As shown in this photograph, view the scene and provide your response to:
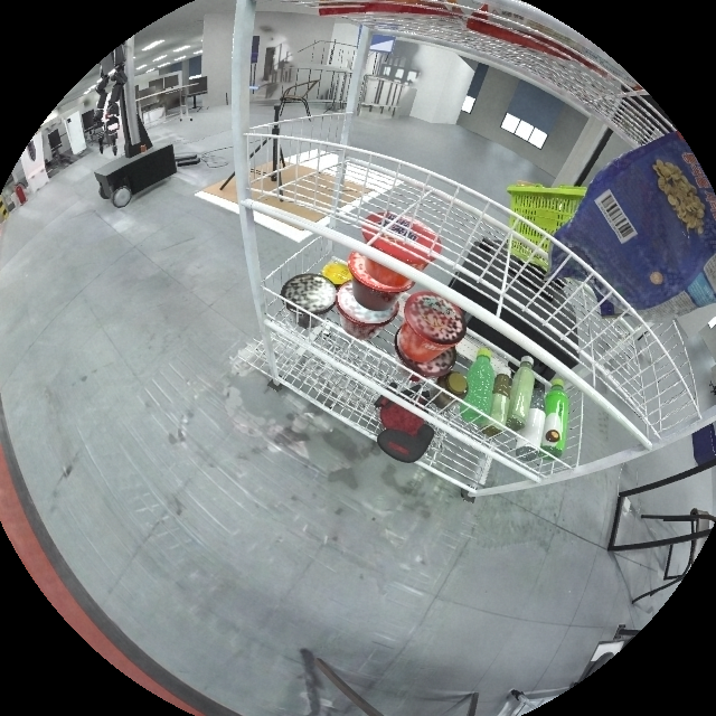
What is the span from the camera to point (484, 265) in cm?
92.4

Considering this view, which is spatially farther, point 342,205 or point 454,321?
point 342,205

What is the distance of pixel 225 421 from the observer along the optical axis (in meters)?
0.752

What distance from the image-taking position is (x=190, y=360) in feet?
2.707

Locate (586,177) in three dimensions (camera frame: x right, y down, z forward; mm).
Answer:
(788, -622, 543)

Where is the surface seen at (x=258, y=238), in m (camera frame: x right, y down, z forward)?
(-0.495, -0.595, 1.204)

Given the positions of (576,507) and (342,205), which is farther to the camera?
(342,205)

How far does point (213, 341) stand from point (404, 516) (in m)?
0.862

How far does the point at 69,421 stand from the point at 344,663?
124.2 cm

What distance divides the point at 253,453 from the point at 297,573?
1.226 feet

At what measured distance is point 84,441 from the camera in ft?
1.888

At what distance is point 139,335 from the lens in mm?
827

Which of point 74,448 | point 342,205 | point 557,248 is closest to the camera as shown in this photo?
point 557,248

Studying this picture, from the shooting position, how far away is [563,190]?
36.0 cm

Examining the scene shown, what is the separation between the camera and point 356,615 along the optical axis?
0.519 meters

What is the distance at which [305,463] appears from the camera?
738 millimetres

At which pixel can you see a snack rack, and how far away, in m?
(243, 109), 0.186 m

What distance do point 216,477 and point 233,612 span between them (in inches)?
16.58

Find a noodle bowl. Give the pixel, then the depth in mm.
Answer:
(361, 291), 437 mm
